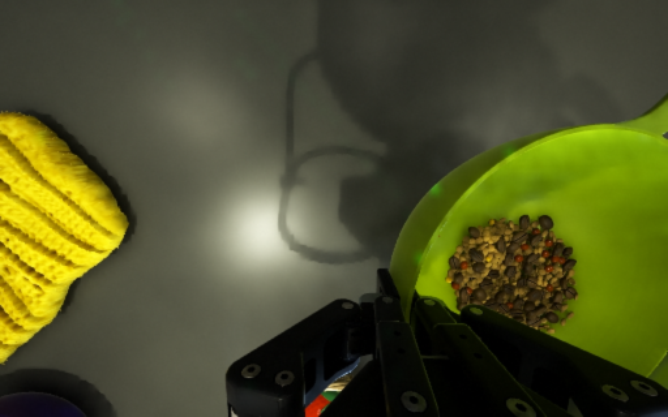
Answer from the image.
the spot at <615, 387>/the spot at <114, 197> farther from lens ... spot at <114, 197>
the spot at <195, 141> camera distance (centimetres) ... 24.0
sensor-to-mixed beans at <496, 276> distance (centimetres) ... 22.0
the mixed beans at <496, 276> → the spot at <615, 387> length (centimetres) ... 15.3
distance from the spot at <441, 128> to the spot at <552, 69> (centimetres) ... 11.1
